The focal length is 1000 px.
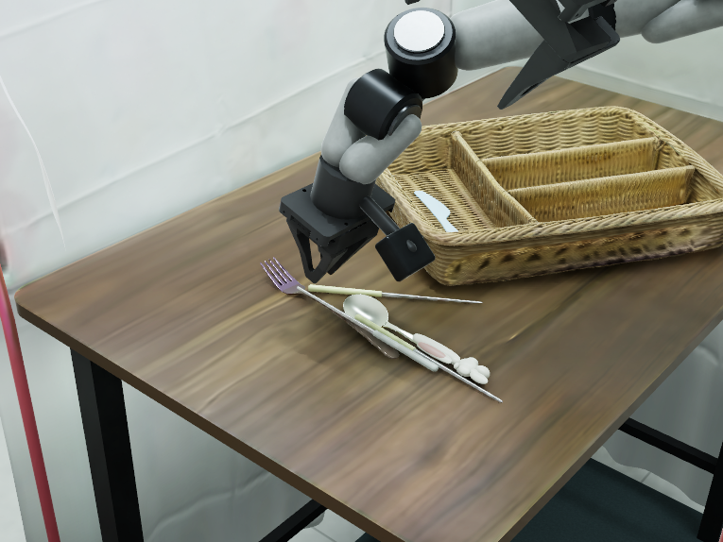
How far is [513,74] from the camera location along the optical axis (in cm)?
168.0

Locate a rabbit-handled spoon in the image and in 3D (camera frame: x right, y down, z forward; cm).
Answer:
(470, 365), at (10.4, 9.1, 94.6)

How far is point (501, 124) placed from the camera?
1322mm

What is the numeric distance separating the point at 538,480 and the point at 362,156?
1.061 feet

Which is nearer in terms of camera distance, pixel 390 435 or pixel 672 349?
pixel 390 435

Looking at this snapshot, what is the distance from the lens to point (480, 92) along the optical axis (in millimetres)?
1605

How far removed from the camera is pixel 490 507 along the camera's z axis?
0.80 meters

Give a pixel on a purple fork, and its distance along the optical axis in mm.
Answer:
[379, 345], 985 mm

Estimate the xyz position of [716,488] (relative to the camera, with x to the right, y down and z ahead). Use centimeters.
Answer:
(61.2, 37.5, 169.5)

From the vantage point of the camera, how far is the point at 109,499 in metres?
1.20

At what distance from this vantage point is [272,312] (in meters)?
1.04

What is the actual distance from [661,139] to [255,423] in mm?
703

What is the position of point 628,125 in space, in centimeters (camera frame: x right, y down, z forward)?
(36.6, -20.0, 135.5)

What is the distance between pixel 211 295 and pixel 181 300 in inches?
1.25

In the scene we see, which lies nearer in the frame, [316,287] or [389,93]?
[389,93]

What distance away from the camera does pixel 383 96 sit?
885 mm

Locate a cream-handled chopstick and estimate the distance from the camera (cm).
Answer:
(316, 287), 107.3 cm

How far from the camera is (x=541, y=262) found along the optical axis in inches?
43.31

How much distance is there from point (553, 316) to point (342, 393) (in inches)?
10.13

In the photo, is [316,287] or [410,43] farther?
[316,287]
